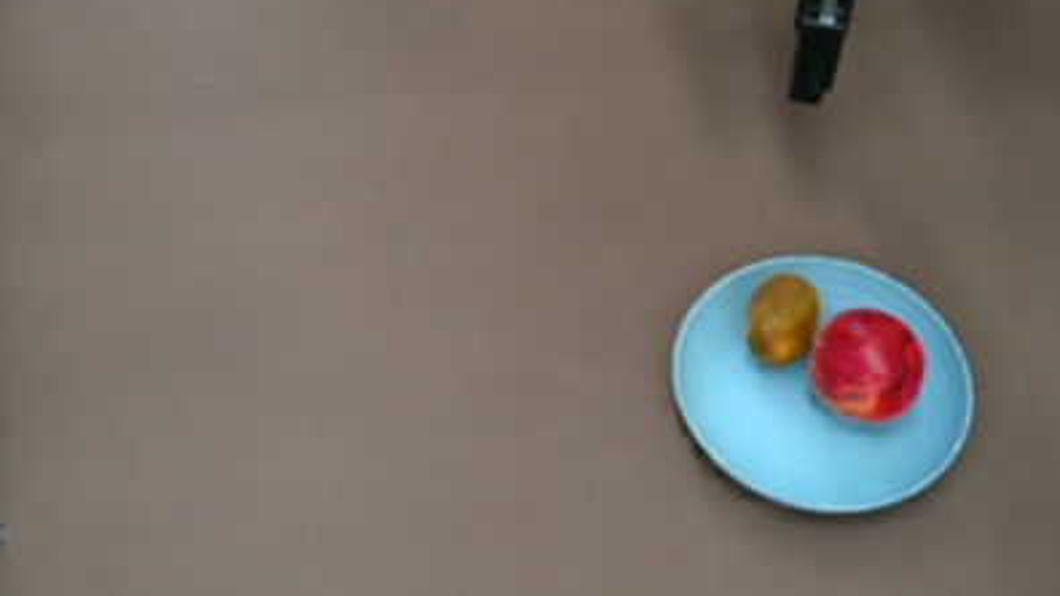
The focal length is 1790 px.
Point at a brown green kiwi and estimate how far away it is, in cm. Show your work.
Pixel: (768, 320)
Endpoints: (766, 364), (796, 274)
Apparent size = √((796 - 766)² + (364 - 274)²) = 95 px
Physical size ≈ 6.6 cm
Depth = focal length × physical size / apparent size = 1790 × 6.6 / 95 = 124.4 cm
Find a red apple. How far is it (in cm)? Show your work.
Pixel: (843, 369)
Endpoints: (816, 340), (917, 391)
Apparent size = √((917 - 816)² + (391 - 340)²) = 113 px
Physical size ≈ 7.4 cm
Depth = focal length × physical size / apparent size = 1790 × 7.4 / 113 = 117.2 cm
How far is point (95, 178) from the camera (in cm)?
132.0
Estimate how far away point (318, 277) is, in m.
1.270
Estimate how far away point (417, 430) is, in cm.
119.6
